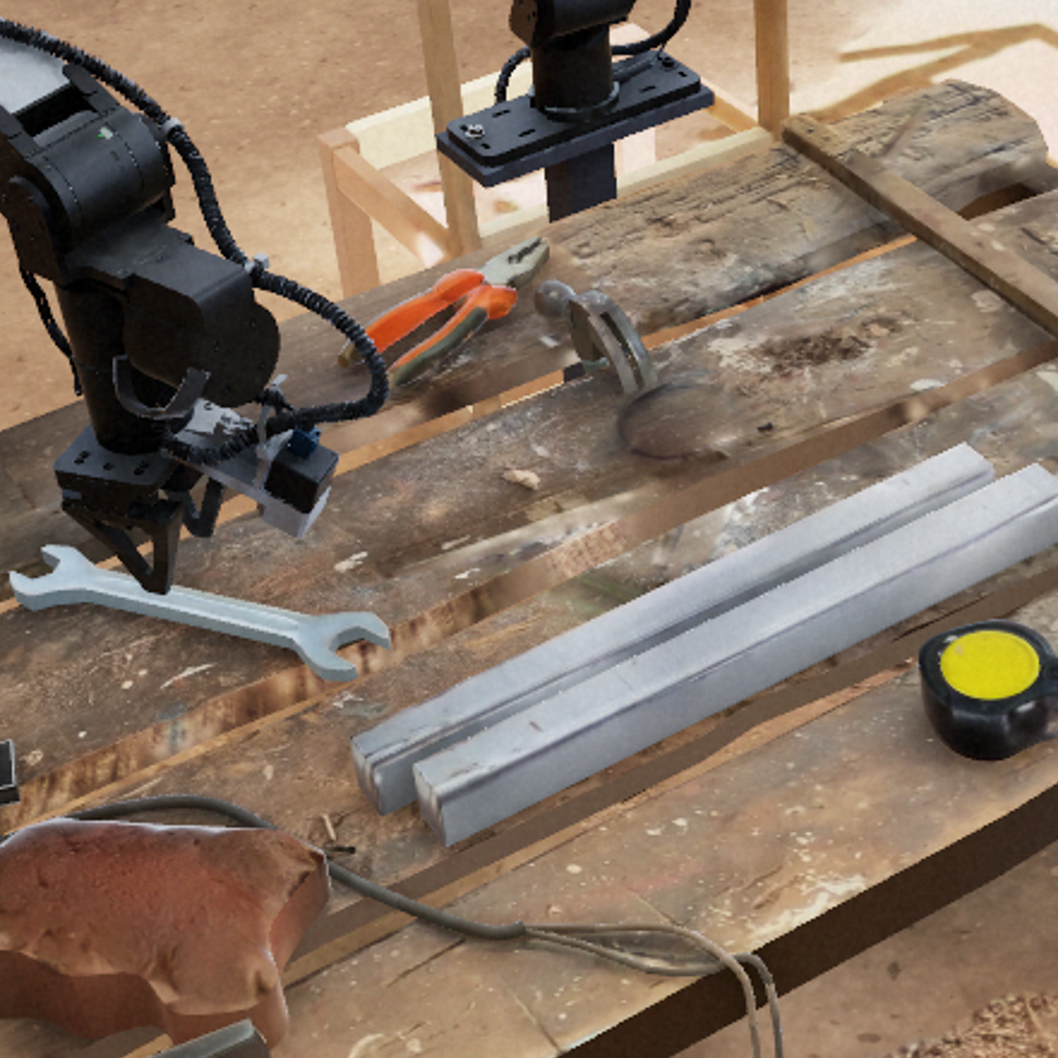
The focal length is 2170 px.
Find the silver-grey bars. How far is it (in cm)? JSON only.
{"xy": [804, 612], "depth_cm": 120.6}
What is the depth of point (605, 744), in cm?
117.0
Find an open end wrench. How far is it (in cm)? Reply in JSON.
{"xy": [241, 615], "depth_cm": 128.7}
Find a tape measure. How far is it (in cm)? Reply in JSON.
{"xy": [1020, 682], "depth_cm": 114.8}
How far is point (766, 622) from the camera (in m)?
1.200
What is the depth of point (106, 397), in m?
1.170
